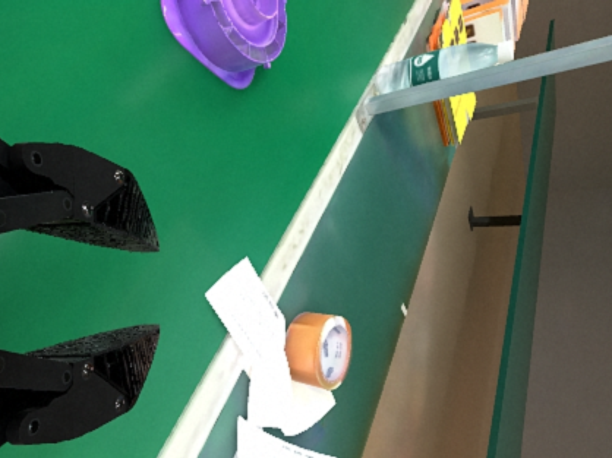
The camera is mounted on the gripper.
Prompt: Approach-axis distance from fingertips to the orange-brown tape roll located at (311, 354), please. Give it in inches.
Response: About 12.7 in

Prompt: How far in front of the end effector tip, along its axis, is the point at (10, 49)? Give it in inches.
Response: About 2.4 in

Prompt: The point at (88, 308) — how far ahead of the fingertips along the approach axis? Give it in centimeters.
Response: About 12.2 cm

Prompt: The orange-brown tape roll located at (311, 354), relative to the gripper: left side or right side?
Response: Right

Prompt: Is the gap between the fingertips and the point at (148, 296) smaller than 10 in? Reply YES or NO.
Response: YES

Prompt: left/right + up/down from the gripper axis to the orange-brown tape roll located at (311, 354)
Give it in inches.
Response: 2.5 in right, then 3.6 in down

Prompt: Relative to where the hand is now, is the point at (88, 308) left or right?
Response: Left

